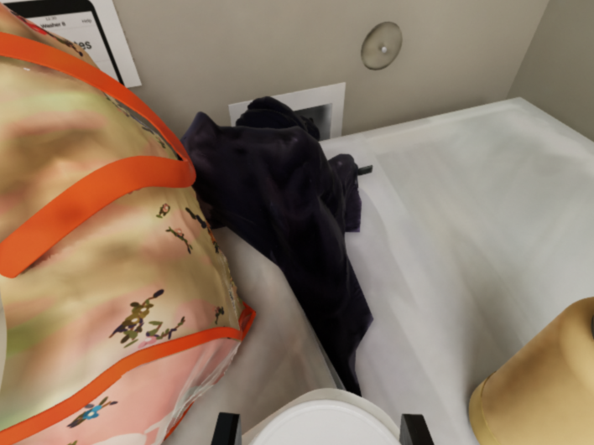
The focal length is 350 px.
For alignment with the dark clothing located at <270, 194>, how should the TCP move sideways and vertically in the tool frame? Round it. Use a full sentence.
The lateral and vertical move bringing the gripper in line with the dark clothing located at <270, 194> is 5 cm left and 1 cm up.

What's the forward offset of the dark clothing located at <270, 194> from the fingertips along the tool axis? Round it. Use a full sentence.
In the gripper's forward direction, the gap from the tips to the dark clothing located at <270, 194> measures 34 cm.

